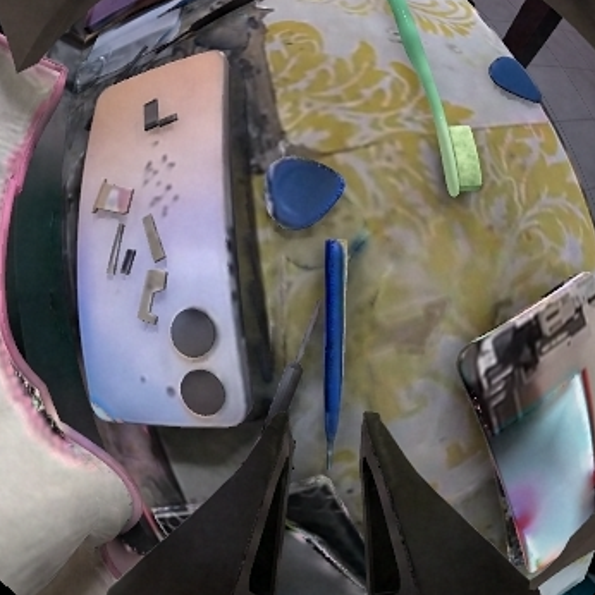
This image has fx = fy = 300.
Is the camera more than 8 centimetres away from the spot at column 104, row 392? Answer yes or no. yes
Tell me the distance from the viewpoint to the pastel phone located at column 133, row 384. 10.6 centimetres
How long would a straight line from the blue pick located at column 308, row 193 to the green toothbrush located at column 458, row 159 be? 6.1 centimetres
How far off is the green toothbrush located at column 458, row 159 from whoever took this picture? 9.6 centimetres
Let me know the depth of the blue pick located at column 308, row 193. 11.2 centimetres
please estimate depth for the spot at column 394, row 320 11.1 centimetres
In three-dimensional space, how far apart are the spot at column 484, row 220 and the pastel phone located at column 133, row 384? 15.6 centimetres
